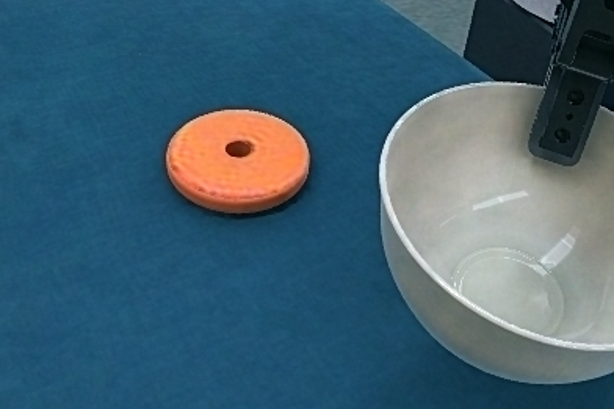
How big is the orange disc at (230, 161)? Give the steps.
Physical size: about 8.6 cm
Opposite edges: (166, 161), (309, 161)
Size in the image = 309 - 166 = 143 px
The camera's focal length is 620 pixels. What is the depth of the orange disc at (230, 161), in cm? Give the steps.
Distance = focal length * physical size / size in the image = 620 * 8.6 / 143 = 37.3 cm
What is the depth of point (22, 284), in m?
0.308
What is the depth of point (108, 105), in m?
0.436
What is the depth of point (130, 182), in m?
0.373
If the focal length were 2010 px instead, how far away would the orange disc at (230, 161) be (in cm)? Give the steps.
Distance = focal length * physical size / size in the image = 2010 * 8.6 / 143 = 120.9 cm
